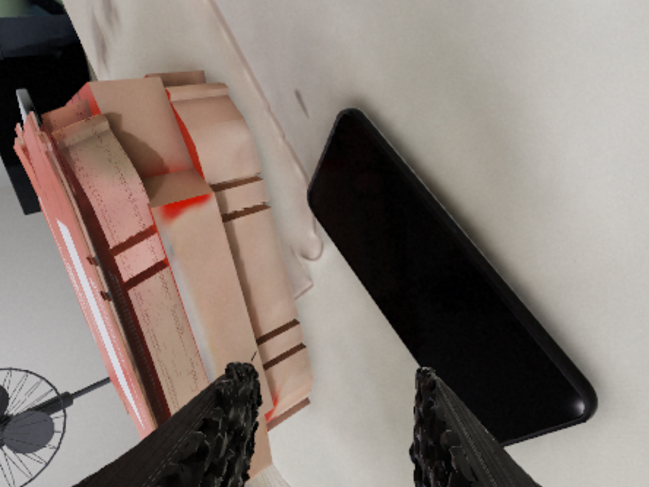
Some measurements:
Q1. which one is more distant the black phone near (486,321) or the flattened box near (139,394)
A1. the flattened box

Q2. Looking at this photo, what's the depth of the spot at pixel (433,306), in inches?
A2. 7.8 in

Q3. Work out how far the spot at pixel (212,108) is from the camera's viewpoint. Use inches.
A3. 11.8 in

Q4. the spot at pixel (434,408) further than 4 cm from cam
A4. yes

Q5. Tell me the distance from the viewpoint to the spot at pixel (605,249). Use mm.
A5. 135 mm

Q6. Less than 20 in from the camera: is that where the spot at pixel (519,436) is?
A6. yes

